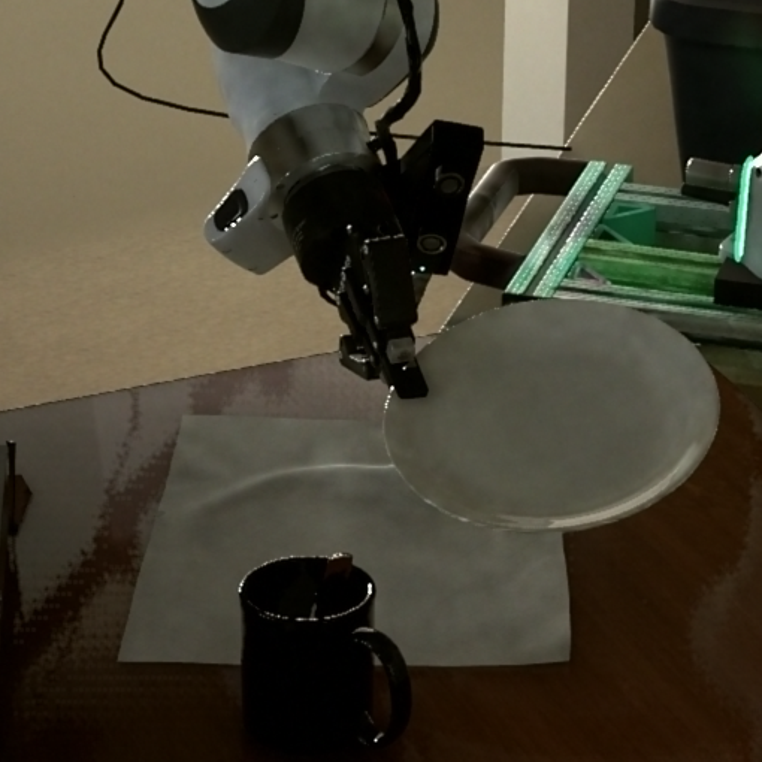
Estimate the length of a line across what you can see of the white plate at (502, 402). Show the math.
True span ≈ 22.0 cm
Opposite edges: (383, 416), (718, 416)
Span in pixels = 718 - 383 = 335 px
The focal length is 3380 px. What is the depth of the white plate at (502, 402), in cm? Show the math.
Depth = focal length × true span / span in pixels = 3380 × 22.0 / 335 = 222.0 cm
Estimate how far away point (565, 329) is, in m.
2.28
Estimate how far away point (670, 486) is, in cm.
214.7
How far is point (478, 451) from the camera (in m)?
2.20
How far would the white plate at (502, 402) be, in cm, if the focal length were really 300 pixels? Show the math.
Depth = focal length × true span / span in pixels = 300 × 22.0 / 335 = 19.7 cm
